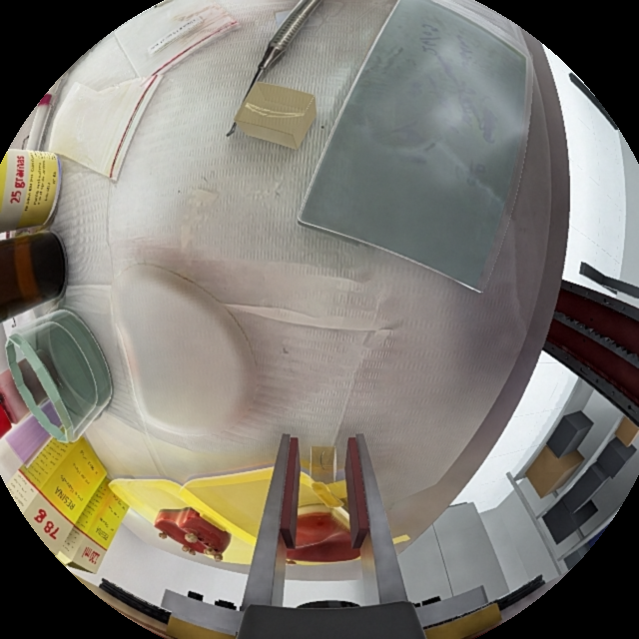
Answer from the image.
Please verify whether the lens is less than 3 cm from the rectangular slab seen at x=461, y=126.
no
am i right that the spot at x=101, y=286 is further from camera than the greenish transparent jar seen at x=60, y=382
yes
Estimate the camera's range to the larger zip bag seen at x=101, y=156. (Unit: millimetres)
61
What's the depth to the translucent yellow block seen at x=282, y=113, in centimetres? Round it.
5
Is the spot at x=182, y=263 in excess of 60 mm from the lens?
yes
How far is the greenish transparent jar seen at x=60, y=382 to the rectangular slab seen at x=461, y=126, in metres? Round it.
0.20
